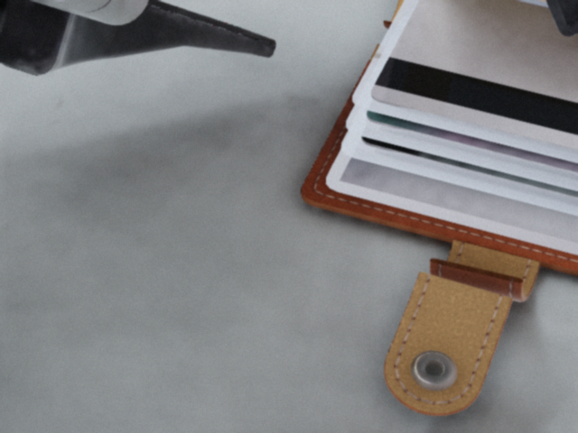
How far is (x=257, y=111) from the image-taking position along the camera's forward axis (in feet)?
1.626

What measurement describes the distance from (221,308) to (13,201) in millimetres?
64

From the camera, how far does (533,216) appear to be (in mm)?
462

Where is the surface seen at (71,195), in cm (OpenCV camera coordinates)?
(-5.5, -0.5, 47.1)

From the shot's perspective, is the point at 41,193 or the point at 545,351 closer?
the point at 545,351

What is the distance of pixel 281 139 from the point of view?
0.488m

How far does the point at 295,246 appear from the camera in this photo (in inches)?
18.07

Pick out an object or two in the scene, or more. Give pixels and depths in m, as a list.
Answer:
- card holder (365, 188): 0.469 m

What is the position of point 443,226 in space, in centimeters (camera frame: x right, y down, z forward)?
(3.8, 0.3, 46.0)

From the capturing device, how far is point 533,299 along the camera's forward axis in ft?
1.469

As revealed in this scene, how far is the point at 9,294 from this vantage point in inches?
17.53

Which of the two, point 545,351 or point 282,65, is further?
point 282,65

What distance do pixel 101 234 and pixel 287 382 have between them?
6.6 cm

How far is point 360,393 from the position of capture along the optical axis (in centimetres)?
42.5

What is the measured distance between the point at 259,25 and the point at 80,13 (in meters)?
0.189

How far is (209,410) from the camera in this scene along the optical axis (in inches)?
16.55

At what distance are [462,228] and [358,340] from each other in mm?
44

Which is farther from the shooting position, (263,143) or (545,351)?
(263,143)
